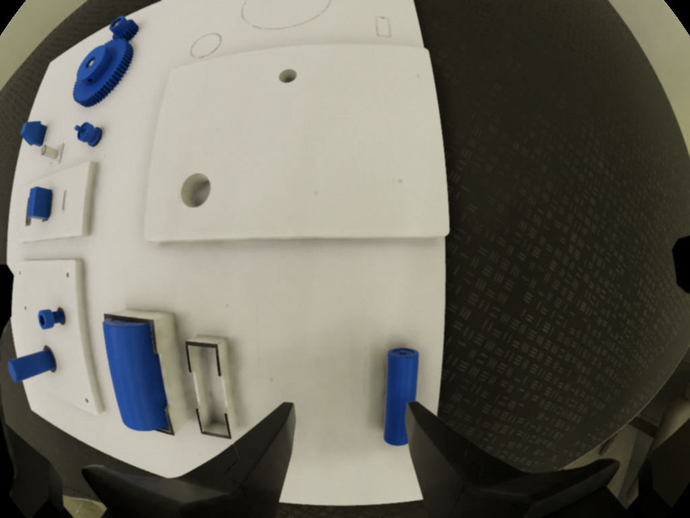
camera depth of the blue small gear at (x=126, y=27) - 12.2 cm
camera depth of the blue thin rod at (x=397, y=362) - 11.9 cm
camera depth of the blue peg at (x=44, y=360) - 11.3 cm
camera depth of the blue thick cylinder at (x=131, y=364) - 10.2 cm
camera depth of the large blue gear at (x=109, y=72) - 12.4 cm
camera depth of the small blue fastener at (x=50, y=318) - 11.0 cm
the spot at (x=284, y=369) depth estimate - 13.3 cm
camera depth of the spot at (x=195, y=438) - 13.2 cm
